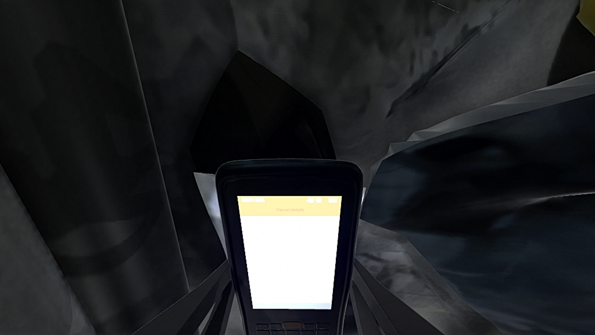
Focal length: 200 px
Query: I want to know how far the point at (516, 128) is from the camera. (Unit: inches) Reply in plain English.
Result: Along the camera's viewing axis, the point at (516, 128) is 4.7 in out.
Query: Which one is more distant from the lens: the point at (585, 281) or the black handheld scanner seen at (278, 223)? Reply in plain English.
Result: Looking at the point at (585, 281) and the black handheld scanner seen at (278, 223), the one further back is the point at (585, 281).
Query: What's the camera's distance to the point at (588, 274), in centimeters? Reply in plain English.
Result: From the lens, the point at (588, 274) is about 14.7 cm away.
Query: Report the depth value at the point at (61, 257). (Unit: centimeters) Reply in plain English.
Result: The depth of the point at (61, 257) is 10.2 cm.
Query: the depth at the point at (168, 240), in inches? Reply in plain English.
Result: The range from the camera to the point at (168, 240) is 6.0 in.
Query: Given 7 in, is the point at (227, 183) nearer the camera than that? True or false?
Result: True
